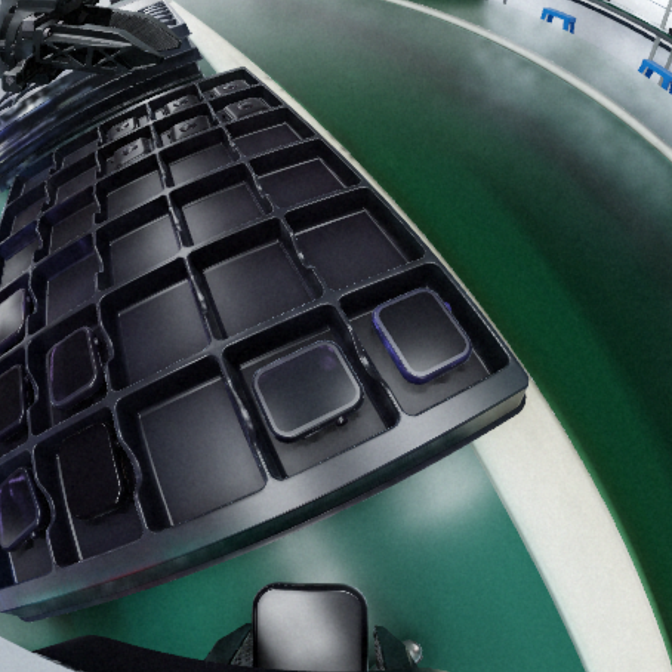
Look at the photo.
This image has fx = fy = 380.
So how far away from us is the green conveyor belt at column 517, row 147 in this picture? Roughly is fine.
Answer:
29 centimeters
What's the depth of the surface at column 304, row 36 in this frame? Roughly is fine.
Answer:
48 centimeters
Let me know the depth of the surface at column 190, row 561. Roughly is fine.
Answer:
14 centimeters
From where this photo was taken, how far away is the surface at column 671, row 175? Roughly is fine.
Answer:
29 centimeters
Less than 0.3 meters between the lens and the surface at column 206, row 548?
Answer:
yes
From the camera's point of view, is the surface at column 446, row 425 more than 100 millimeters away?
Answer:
yes
